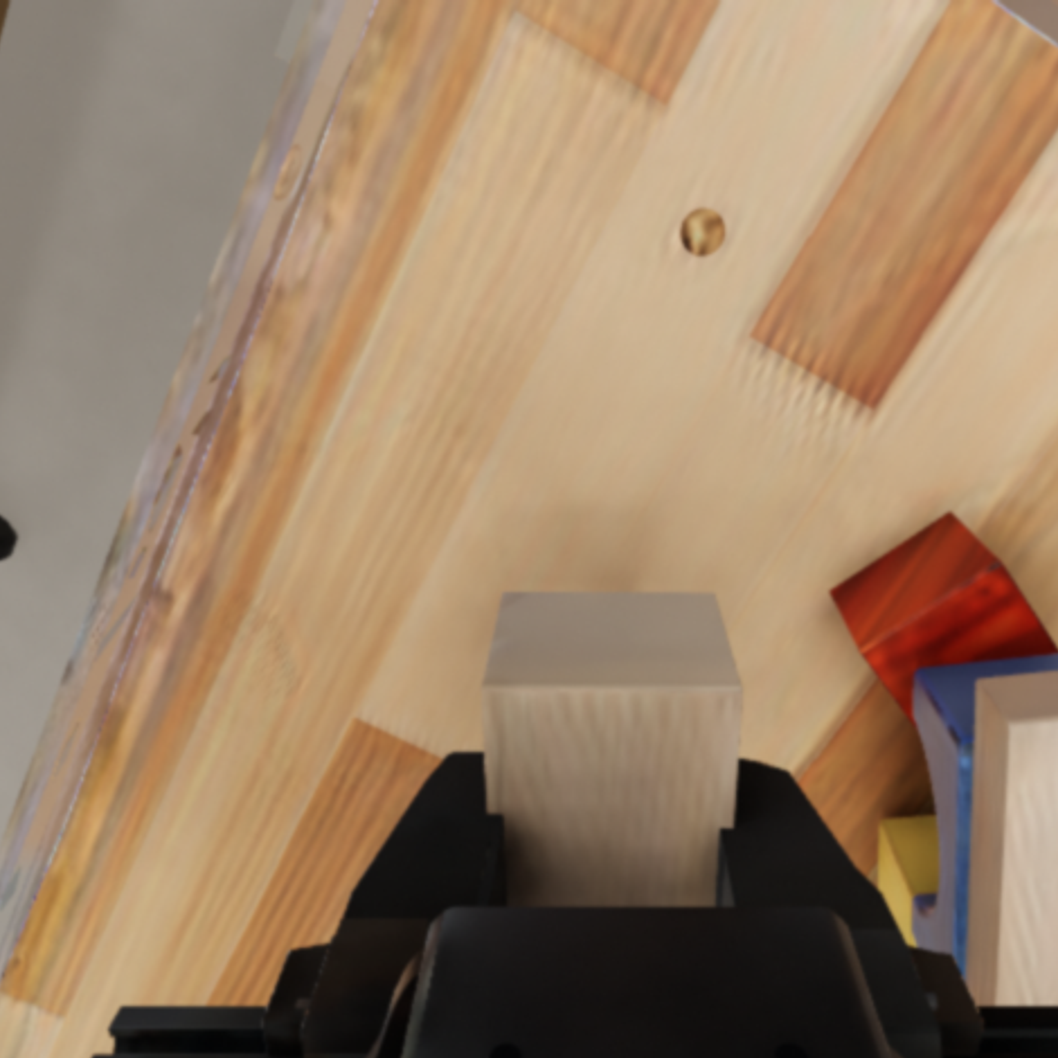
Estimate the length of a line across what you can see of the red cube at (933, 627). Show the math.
Physical size: about 2.8 cm
Endpoints: (872, 668), (1012, 576)
Size in the image = sqrt((1012 - 872)^2 + (668 - 576)^2) = 168 px
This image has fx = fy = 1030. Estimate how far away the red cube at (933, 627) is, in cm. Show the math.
Depth = focal length * physical size / size in the image = 1030 * 2.8 / 168 = 17.2 cm
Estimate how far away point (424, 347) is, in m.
0.192
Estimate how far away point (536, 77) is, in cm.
17.3
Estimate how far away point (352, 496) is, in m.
0.204
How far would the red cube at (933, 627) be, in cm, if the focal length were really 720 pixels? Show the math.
Depth = focal length * physical size / size in the image = 720 * 2.8 / 168 = 12.0 cm
